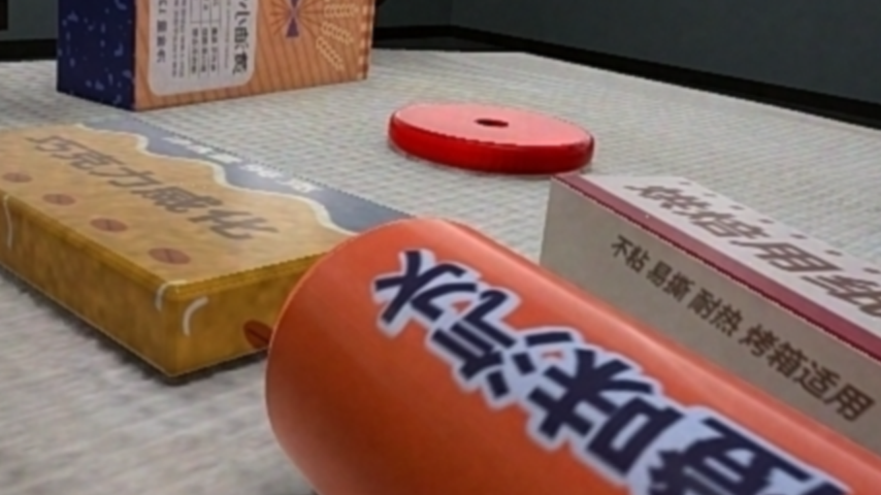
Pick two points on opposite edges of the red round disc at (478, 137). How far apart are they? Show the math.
True span ≈ 9.2 cm
Endpoints: (388, 126), (593, 152)
Span in pixels = √((593 - 388)² + (152 - 126)²) = 207 px
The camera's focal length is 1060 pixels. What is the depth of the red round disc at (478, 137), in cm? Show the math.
Distance from the camera = focal length × true span / span in pixels = 1060 × 9.2 / 207 = 47.1 cm
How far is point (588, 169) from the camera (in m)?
0.482
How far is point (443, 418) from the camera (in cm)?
14.0
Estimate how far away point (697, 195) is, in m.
0.279
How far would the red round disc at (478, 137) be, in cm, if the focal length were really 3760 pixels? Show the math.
Distance from the camera = focal length × true span / span in pixels = 3760 × 9.2 / 207 = 167.1 cm
